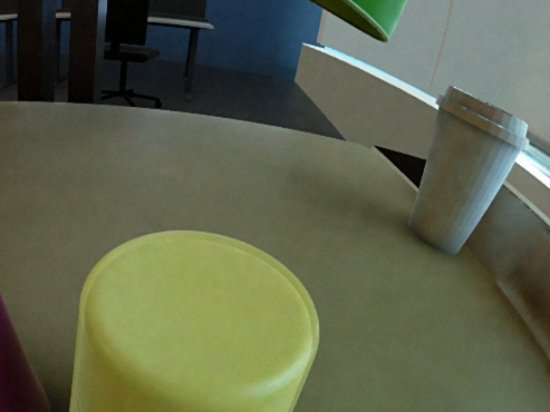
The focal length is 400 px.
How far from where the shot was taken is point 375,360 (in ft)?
0.670

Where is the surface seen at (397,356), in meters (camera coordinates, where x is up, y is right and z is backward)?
(-0.082, 0.075, -0.212)

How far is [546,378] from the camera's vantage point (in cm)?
23.5

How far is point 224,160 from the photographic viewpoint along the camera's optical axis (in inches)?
15.47

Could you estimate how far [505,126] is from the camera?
28.5cm

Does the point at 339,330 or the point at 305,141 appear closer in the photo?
the point at 339,330

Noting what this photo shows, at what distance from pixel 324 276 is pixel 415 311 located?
2.73 inches

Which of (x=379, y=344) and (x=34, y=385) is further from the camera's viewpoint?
(x=379, y=344)

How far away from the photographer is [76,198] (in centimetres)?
26.4

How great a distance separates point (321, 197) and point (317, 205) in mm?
21

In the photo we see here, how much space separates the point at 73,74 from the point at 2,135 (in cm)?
28.4

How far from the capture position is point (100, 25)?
0.580 meters

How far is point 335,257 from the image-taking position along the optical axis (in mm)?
286

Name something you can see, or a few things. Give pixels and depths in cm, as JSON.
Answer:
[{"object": "paper cup", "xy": [469, 124], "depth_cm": 29.7}, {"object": "yellow plastic cup", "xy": [218, 312], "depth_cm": 8.2}]

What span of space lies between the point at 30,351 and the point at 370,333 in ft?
0.606

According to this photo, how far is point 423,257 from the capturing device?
32.9cm

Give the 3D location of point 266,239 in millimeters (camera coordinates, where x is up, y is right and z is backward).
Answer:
(-24, -6, -280)
